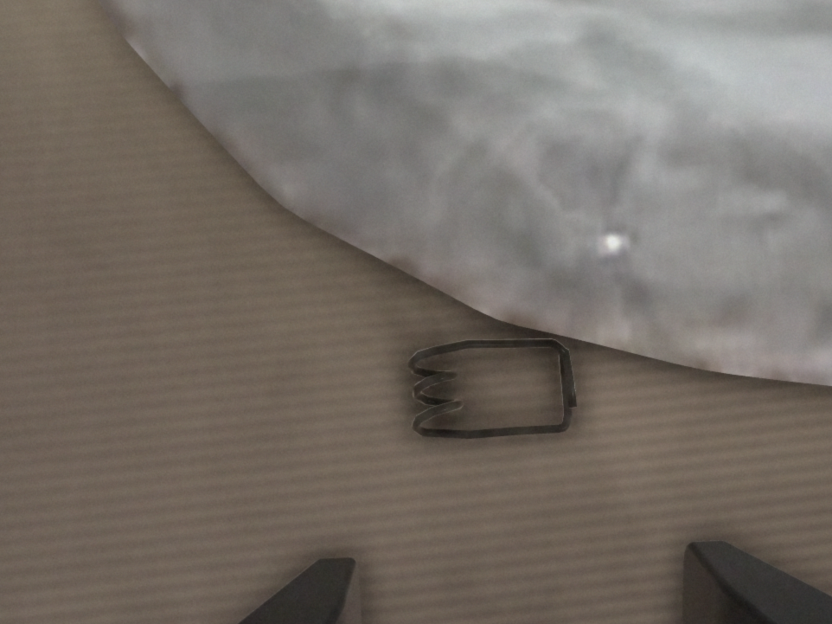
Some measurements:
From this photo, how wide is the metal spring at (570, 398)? 1.3 centimetres
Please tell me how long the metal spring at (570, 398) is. 2.1 centimetres
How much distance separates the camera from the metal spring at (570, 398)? 12.8 centimetres
